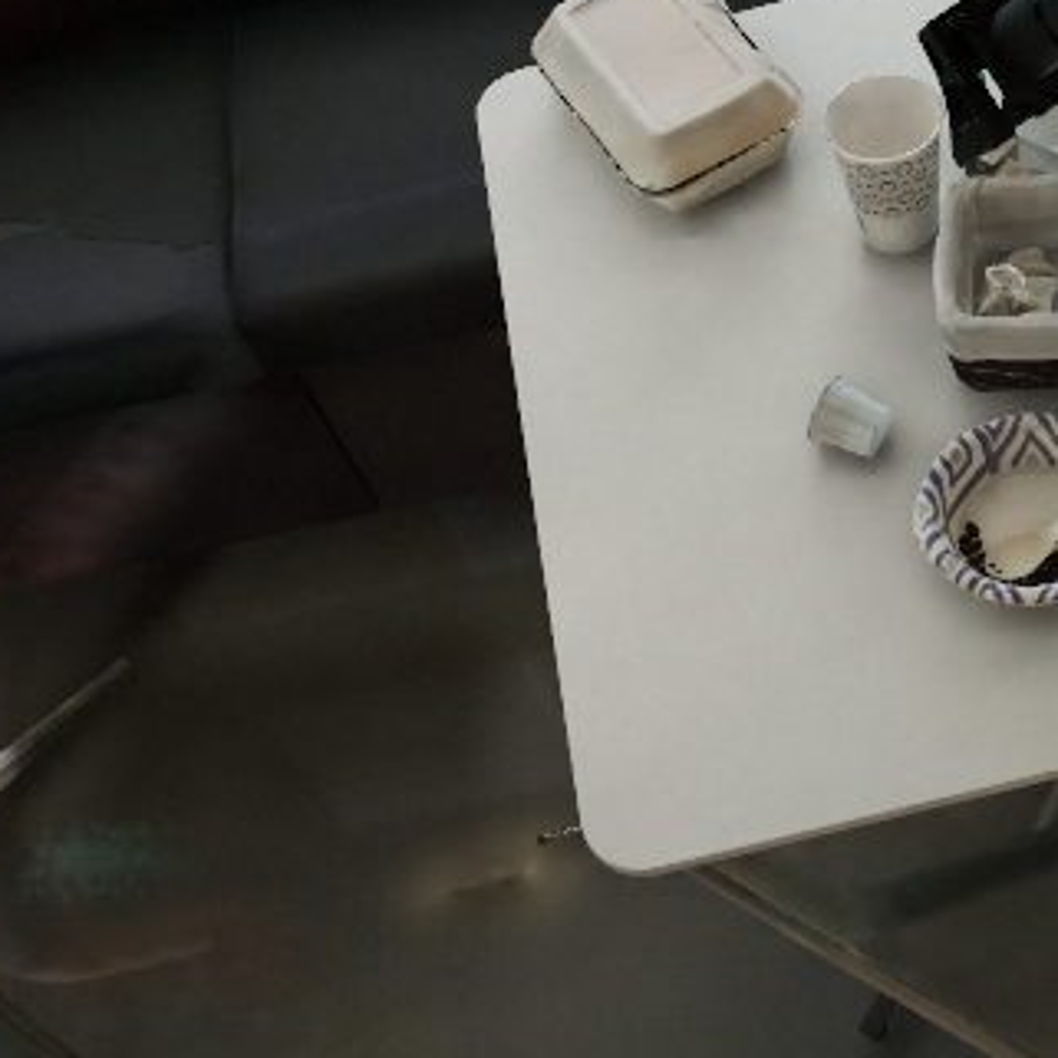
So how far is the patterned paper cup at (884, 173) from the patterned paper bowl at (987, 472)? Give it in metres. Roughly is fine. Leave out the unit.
0.2
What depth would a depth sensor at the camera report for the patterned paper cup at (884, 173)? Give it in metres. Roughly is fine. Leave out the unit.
1.4
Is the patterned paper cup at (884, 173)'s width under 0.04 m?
No
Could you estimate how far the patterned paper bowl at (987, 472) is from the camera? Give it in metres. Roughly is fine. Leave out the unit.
1.3
